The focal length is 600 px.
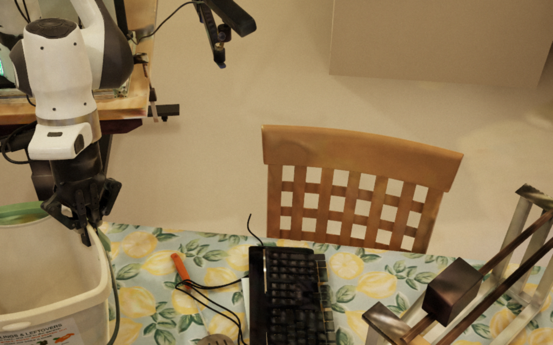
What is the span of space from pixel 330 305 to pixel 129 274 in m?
0.42

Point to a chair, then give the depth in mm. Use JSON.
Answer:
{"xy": [433, 172], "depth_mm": 1266}

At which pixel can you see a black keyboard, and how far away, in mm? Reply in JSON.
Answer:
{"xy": [282, 315], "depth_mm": 1129}

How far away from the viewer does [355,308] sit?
3.884ft

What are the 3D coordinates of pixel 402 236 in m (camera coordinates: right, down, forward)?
(0.283, 0.145, 1.354)

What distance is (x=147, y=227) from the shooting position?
53.01 inches

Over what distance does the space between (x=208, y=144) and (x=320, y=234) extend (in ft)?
4.88

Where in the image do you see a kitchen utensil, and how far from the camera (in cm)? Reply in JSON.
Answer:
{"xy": [212, 340], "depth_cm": 111.2}

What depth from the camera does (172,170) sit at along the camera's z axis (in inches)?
104.65

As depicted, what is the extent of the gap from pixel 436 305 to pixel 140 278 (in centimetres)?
63.8

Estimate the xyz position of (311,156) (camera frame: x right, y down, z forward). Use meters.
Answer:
(0.077, -0.036, 1.320)

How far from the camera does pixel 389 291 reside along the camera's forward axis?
1217mm

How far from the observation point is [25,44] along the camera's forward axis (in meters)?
0.83

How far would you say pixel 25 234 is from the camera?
980mm

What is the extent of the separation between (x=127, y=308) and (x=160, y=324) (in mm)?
78

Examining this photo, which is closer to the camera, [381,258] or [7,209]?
[7,209]

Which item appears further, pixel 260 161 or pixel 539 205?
pixel 260 161

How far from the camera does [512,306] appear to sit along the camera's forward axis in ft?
3.91

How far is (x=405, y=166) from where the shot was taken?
128.7cm
